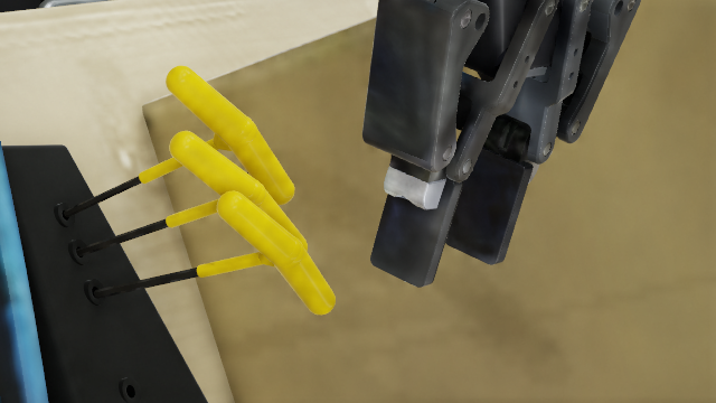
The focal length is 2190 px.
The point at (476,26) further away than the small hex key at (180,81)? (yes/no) no
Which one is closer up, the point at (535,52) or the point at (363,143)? the point at (535,52)
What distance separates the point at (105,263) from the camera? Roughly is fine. 88 centimeters
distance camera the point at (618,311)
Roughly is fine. 87 centimeters
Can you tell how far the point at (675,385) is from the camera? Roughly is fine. 87 centimeters
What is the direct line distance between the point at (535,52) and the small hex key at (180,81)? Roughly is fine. 17 centimeters
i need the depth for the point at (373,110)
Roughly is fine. 68 centimeters
